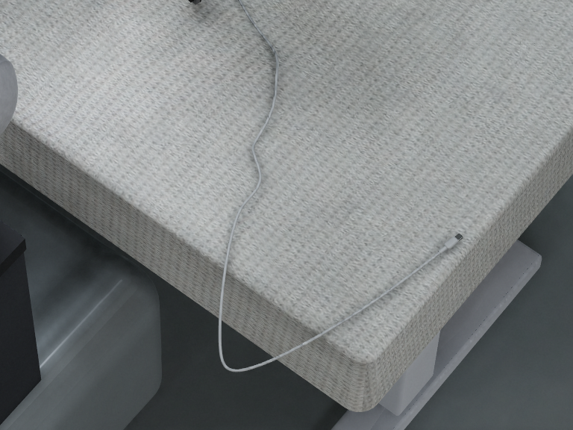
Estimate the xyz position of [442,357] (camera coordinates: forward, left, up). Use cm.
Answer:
(333.7, -20.7, -18.9)

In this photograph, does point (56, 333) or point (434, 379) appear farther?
point (434, 379)

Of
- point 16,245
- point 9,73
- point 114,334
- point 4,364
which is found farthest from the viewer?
point 114,334

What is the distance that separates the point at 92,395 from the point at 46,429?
0.083m

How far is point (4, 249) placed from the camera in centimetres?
259.3

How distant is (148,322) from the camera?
9.905ft

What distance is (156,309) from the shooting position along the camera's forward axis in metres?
3.025

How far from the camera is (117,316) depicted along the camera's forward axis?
2979mm

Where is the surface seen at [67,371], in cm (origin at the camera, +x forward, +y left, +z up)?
(294.2, 25.6, -18.3)

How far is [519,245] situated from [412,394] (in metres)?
0.286

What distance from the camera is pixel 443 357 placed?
3.337 meters

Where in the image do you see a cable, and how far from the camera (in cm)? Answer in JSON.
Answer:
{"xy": [448, 246], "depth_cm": 262.3}

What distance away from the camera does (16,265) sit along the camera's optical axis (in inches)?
104.89

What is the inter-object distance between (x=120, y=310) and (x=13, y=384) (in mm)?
186

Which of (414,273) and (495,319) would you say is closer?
(414,273)

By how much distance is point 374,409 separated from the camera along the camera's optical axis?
10.814 ft

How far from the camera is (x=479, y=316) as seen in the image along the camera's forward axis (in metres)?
3.369

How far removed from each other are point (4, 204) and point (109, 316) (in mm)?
204
